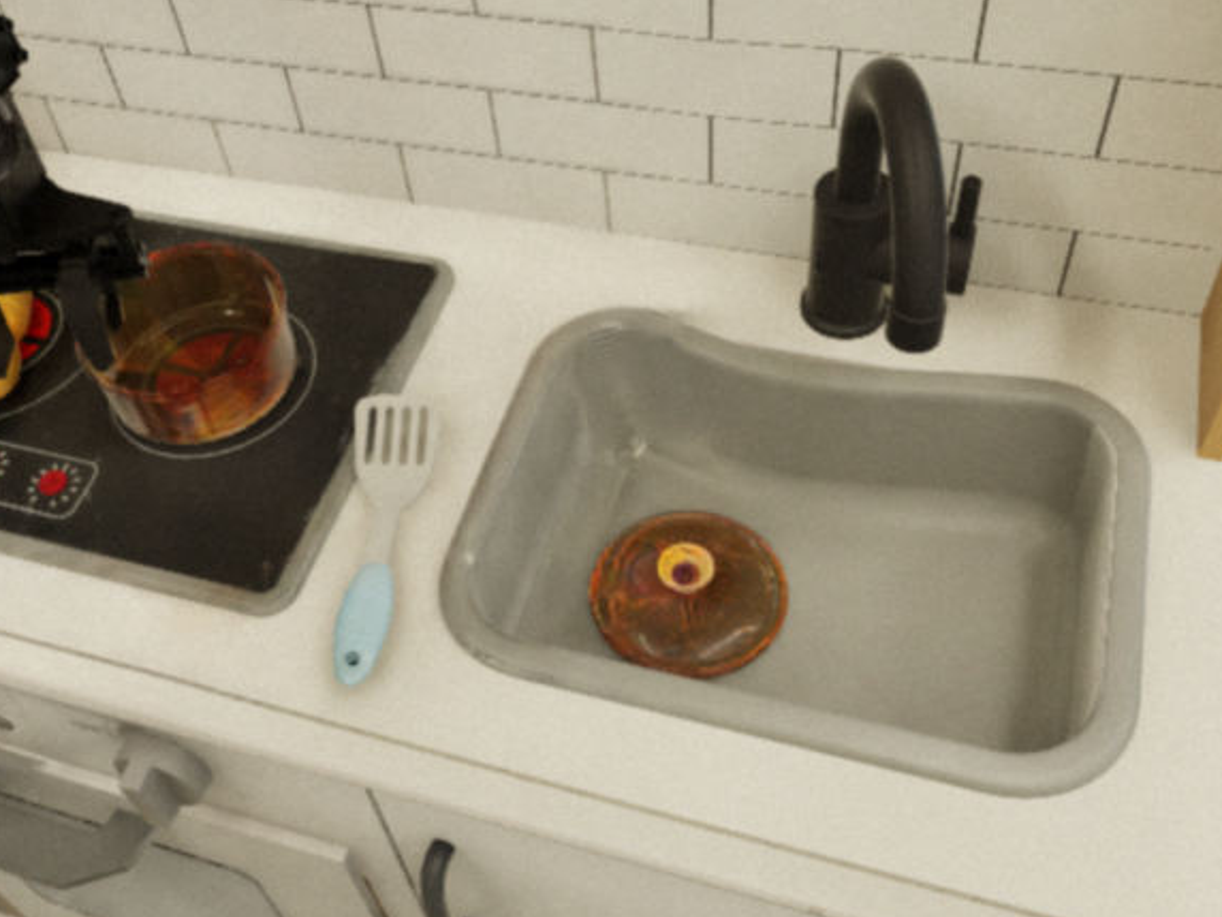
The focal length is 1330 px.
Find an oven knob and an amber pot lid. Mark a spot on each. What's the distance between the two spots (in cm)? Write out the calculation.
Oven knob: at (152, 772), depth ~ 49.6 cm
Amber pot lid: at (659, 612), depth ~ 54.7 cm
Difference across the image ~ 20.1 cm
Depth difference = 54.7 - 49.6 = 5.1 cm
Distance = sqrt(difference across the image**2 + depth difference**2) = sqrt(20.1**2 + 5.1**2) = 20.7 cm
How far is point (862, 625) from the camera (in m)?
0.545
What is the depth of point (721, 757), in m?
0.445
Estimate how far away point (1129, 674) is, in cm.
44.2
